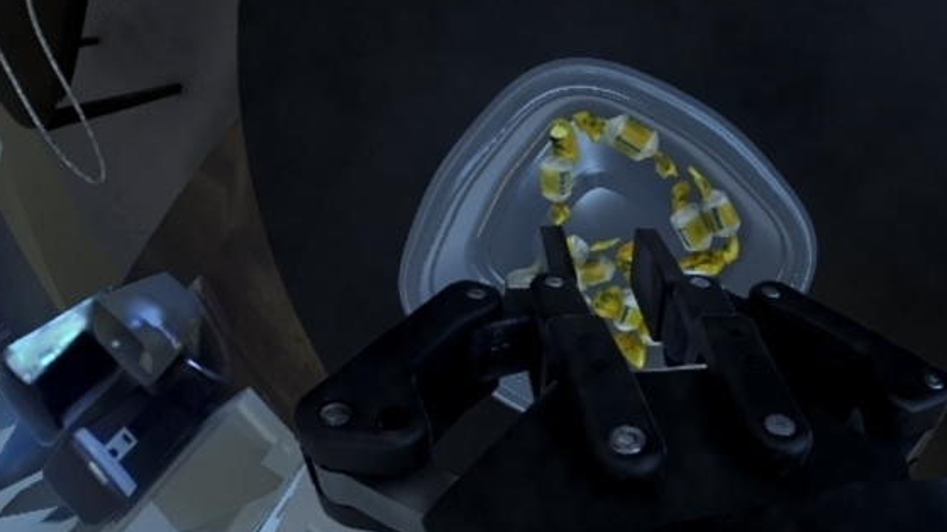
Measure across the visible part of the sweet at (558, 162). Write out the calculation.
Physical size ≈ 5.1 cm
Edges: (551, 219), (564, 119)
Apparent size = √((564 − 551)² + (219 − 119)²) = 101 px
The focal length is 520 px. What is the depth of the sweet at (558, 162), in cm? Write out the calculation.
Distance from the camera = focal length × physical size ÷ apparent size = 520 × 5.1 ÷ 101 = 26.3 cm
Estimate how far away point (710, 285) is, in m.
0.124
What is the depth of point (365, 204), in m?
0.297
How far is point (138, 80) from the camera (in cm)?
116.3
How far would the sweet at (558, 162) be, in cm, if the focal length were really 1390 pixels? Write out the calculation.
Distance from the camera = focal length × physical size ÷ apparent size = 1390 × 5.1 ÷ 101 = 70.2 cm
